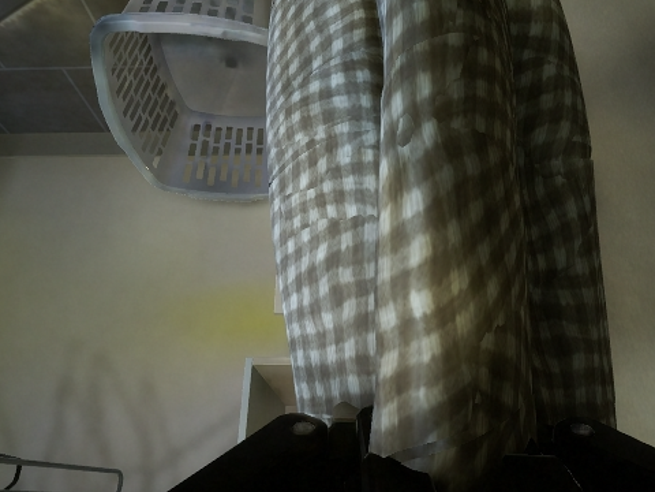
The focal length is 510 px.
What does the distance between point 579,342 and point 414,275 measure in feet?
0.229

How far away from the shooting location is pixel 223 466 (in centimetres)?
9.9

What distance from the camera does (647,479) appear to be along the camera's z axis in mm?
99

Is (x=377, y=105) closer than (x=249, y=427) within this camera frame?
Yes

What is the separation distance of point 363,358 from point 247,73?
1.351 m

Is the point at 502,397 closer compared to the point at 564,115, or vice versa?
the point at 502,397

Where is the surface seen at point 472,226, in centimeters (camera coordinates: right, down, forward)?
(3.0, -0.4, 10.3)

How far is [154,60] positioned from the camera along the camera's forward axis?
1.319 metres

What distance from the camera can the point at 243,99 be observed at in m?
1.464

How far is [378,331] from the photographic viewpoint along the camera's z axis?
10.1cm

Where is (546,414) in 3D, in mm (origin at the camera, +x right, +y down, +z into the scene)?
(55, 42, 126)

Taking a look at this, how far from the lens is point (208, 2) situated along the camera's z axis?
40.62 inches

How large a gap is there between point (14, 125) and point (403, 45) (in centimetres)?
180.5

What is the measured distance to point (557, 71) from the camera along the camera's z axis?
0.514 feet

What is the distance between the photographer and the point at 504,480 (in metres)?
0.095

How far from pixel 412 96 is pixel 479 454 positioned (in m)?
0.071

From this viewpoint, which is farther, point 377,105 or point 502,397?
point 377,105
